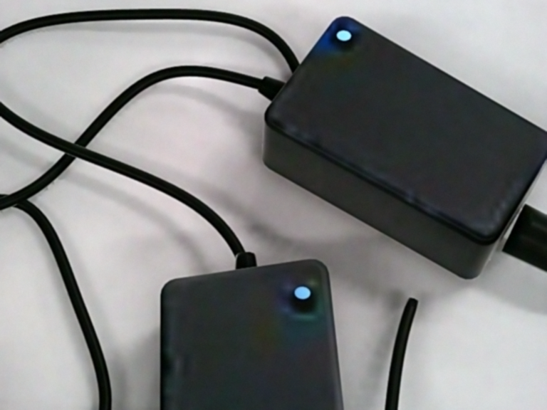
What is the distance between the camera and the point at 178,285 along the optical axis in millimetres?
331

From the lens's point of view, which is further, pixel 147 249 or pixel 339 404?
pixel 147 249

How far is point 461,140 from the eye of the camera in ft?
1.163

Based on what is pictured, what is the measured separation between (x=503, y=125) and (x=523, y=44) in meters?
0.062

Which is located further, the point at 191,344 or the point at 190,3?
the point at 190,3

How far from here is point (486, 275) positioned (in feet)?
1.210

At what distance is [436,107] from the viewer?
35.9 cm

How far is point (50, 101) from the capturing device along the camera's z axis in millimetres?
391

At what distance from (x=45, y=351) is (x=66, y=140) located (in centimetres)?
6.8

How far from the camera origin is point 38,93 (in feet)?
1.286

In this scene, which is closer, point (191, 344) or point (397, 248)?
point (191, 344)

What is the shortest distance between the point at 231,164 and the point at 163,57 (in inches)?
1.86

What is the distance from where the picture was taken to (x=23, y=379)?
0.349m

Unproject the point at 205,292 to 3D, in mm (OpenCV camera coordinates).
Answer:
(-19, 24, 330)

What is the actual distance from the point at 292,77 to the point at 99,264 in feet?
0.273

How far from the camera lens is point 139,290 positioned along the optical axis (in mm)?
362

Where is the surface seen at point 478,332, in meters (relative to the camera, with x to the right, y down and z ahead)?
(0.063, 0.039, 0.360)
